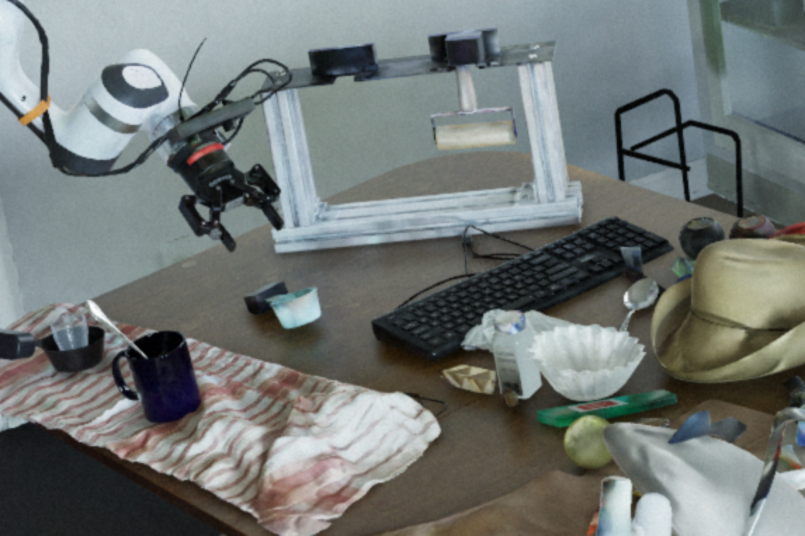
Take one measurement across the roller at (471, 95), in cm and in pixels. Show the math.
Actual size ≈ 17.4 cm
Opposite edges: (465, 32), (476, 147)
Apparent size = sqrt((476 - 465)^2 + (147 - 32)^2) = 116 px
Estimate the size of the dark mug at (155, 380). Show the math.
Actual size ≈ 12.4 cm
Opposite edges: (143, 335), (167, 422)
Apparent size = sqrt((167 - 143)^2 + (422 - 335)^2) = 90 px
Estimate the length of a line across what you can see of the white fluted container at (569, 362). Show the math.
Actual size ≈ 13.2 cm
Opposite edges: (534, 362), (638, 362)
Apparent size = 638 - 534 = 104 px
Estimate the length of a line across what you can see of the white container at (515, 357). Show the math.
Actual size ≈ 8.9 cm
Opposite edges: (511, 333), (522, 398)
Apparent size = sqrt((522 - 511)^2 + (398 - 333)^2) = 66 px
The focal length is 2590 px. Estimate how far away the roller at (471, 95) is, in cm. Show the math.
Depth = focal length * actual size / apparent size = 2590 * 17.4 / 116 = 388.5 cm
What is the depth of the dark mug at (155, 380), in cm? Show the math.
Depth = focal length * actual size / apparent size = 2590 * 12.4 / 90 = 356.8 cm
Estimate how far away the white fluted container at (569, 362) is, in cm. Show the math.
Depth = focal length * actual size / apparent size = 2590 * 13.2 / 104 = 328.7 cm
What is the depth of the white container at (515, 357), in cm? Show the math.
Depth = focal length * actual size / apparent size = 2590 * 8.9 / 66 = 349.3 cm
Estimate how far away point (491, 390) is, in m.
3.37
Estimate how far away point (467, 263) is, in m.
3.78
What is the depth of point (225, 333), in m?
3.70
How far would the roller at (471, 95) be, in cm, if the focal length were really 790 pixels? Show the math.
Depth = focal length * actual size / apparent size = 790 * 17.4 / 116 = 118.5 cm
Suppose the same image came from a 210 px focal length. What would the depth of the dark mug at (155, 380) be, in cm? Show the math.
Depth = focal length * actual size / apparent size = 210 * 12.4 / 90 = 28.9 cm
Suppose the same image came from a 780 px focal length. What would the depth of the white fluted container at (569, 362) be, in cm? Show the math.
Depth = focal length * actual size / apparent size = 780 * 13.2 / 104 = 99.0 cm
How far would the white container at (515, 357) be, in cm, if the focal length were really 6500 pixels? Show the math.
Depth = focal length * actual size / apparent size = 6500 * 8.9 / 66 = 876.5 cm
